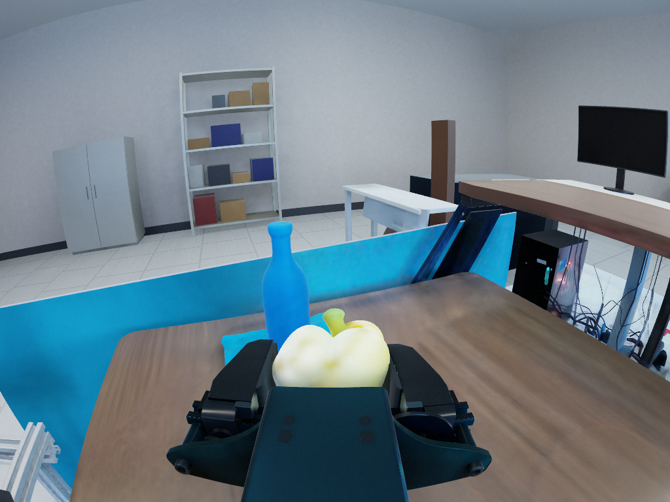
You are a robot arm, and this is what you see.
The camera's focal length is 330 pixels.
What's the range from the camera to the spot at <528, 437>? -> Somewhere near 0.167m.
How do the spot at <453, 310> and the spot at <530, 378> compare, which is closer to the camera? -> The spot at <530, 378> is closer to the camera.
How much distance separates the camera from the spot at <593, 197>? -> About 0.301m from the camera.
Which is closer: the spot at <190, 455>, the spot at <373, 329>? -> The spot at <190, 455> is nearer.
